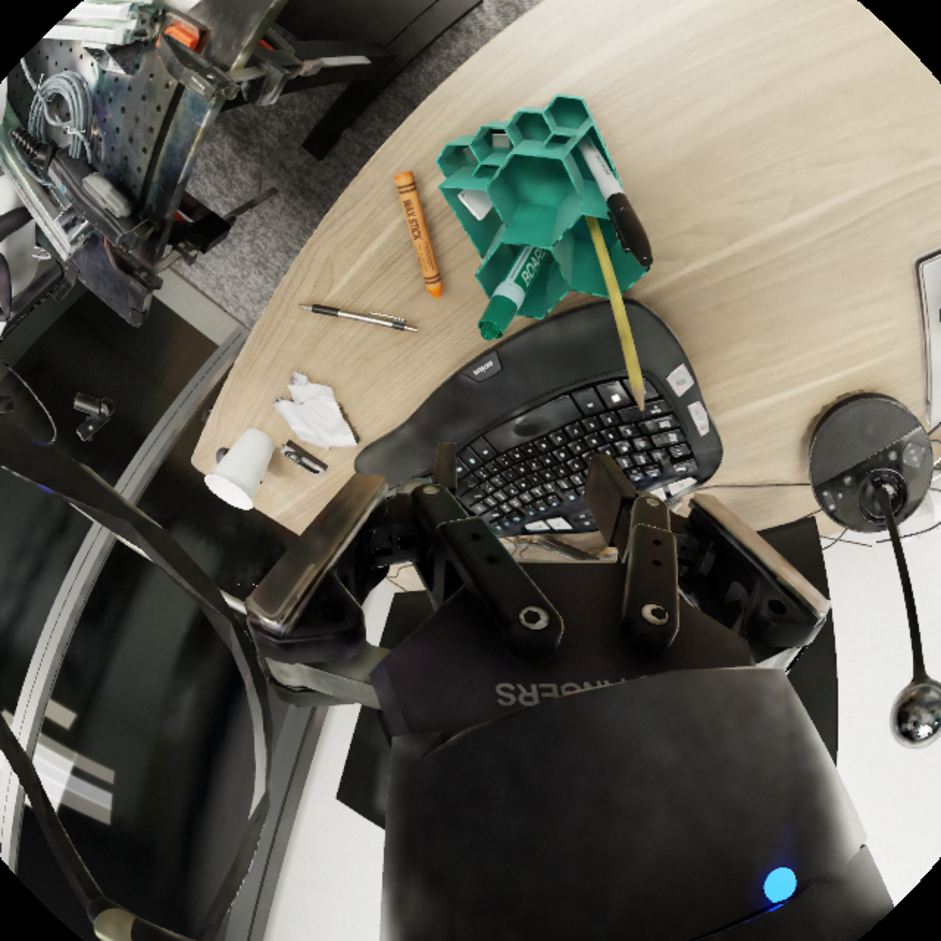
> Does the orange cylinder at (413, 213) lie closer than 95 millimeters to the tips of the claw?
no
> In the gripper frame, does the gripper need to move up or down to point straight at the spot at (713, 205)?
up
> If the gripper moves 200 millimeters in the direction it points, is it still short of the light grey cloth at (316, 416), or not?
yes
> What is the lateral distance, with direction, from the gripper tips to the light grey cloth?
left: 219 millimeters
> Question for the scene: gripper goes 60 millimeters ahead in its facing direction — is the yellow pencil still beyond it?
yes
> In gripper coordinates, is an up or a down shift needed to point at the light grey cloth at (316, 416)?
down
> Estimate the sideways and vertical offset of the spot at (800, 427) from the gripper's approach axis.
right: 342 millimeters, then down: 44 millimeters
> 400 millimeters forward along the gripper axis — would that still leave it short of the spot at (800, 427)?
no
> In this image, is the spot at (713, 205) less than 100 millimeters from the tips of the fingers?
no
